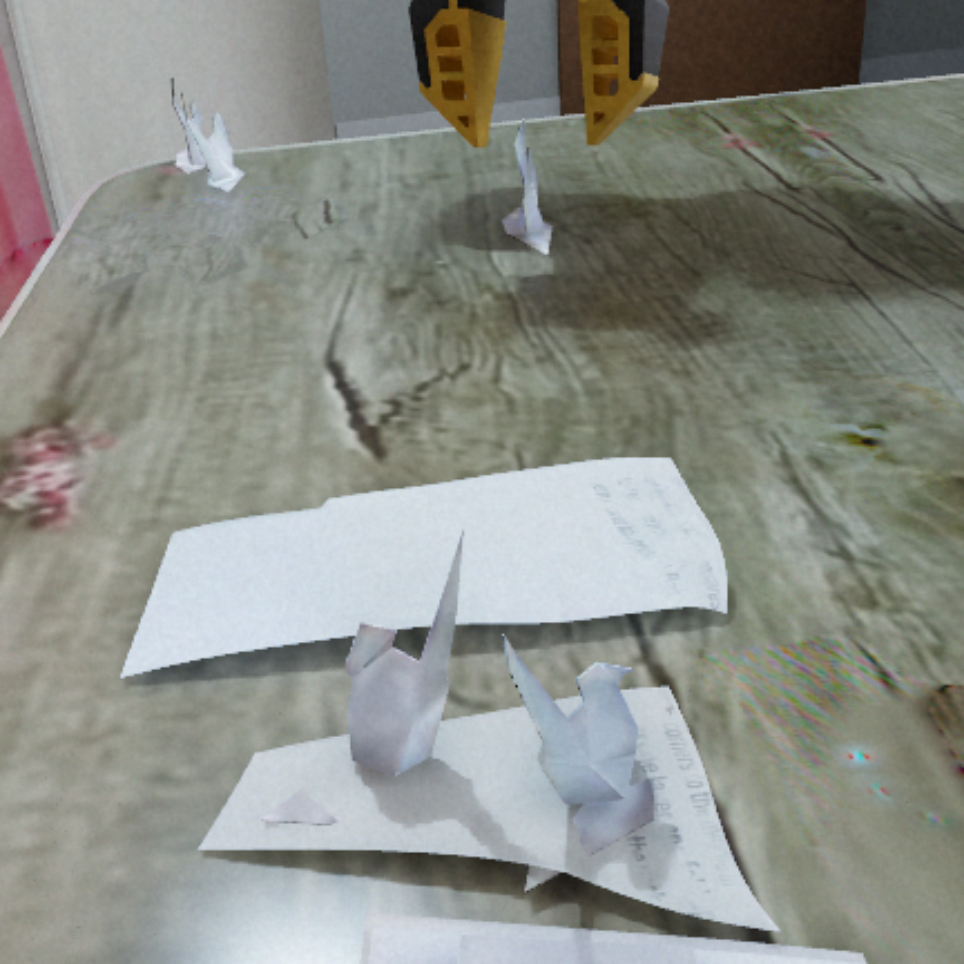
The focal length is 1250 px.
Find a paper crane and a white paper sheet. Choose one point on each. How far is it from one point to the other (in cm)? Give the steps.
Paper crane: pixel (521, 222), depth ~ 56.3 cm
White paper sheet: pixel (215, 596), depth ~ 32.9 cm
Gap in the image plane ~ 18.6 cm
Depth gap = 56.3 - 32.9 = 23.4 cm
Distance = sqrt(gap in the image plane**2 + depth gap**2) = sqrt(18.6**2 + 23.4**2) = 29.9 cm
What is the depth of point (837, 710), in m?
0.276
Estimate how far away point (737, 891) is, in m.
0.233
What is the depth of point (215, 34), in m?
1.666
